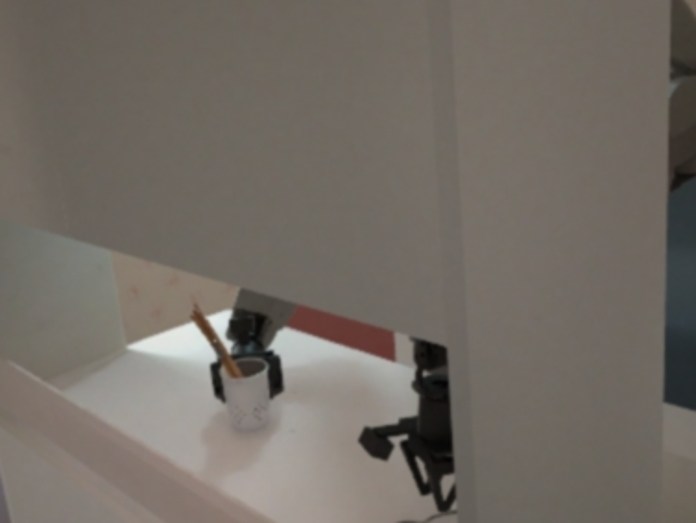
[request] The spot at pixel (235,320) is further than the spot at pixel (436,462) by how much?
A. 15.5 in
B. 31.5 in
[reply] A
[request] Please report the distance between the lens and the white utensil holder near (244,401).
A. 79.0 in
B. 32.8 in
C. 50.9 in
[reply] C
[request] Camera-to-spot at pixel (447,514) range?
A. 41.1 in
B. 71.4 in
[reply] A
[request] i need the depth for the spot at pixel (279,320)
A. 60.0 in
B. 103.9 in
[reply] A
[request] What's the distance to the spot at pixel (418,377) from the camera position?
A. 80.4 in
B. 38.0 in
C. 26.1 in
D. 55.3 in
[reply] B
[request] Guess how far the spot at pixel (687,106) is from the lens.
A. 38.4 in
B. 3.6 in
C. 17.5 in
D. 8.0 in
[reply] A
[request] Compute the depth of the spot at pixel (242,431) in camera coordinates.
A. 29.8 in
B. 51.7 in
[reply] B
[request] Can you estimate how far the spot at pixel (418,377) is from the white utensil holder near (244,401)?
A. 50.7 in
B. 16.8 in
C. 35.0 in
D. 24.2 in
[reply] B
